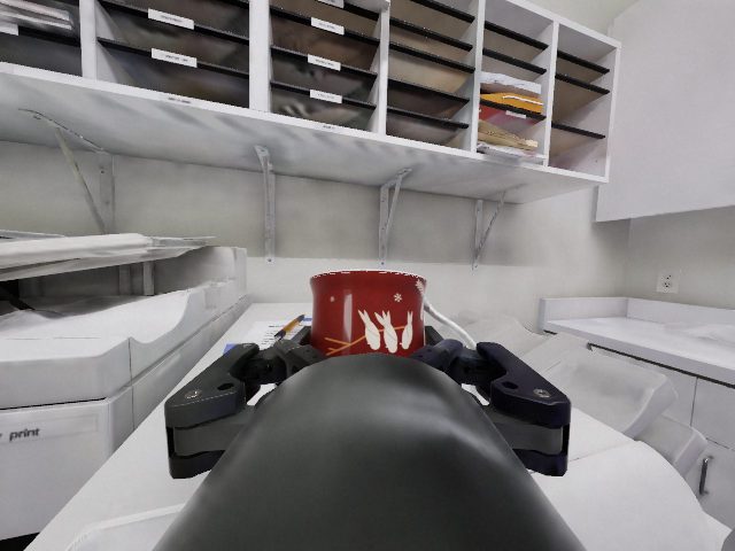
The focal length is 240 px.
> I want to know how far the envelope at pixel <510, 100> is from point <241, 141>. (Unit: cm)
Around 68.8 cm
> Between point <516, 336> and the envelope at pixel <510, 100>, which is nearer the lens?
Point <516, 336>
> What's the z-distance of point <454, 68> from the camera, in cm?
Around 57.6 cm
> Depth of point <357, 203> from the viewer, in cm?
Around 84.3 cm
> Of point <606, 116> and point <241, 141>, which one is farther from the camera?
Point <606, 116>
